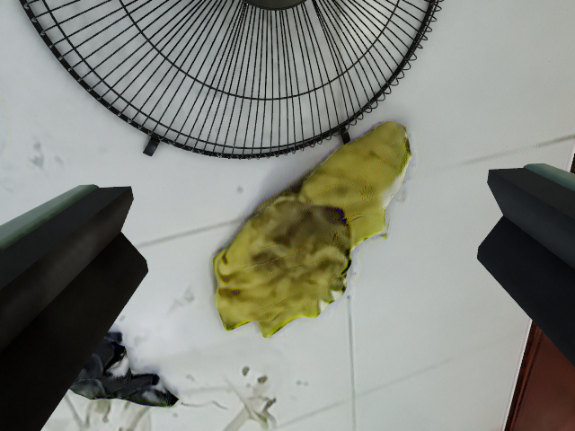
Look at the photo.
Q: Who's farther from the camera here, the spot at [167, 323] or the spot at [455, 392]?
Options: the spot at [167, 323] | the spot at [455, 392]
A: the spot at [455, 392]
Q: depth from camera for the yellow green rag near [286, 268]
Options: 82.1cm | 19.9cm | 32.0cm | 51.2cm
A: 51.2cm
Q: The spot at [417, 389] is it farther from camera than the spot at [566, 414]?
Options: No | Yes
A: No
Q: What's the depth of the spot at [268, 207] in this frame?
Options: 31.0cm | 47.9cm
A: 47.9cm
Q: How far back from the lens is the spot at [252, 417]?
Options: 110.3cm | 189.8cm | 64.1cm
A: 64.1cm
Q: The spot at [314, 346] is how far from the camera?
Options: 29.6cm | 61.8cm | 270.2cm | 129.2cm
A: 61.8cm
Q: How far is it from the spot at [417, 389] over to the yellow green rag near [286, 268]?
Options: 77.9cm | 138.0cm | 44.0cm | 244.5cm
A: 44.0cm
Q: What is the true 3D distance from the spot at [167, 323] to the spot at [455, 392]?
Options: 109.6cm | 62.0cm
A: 62.0cm
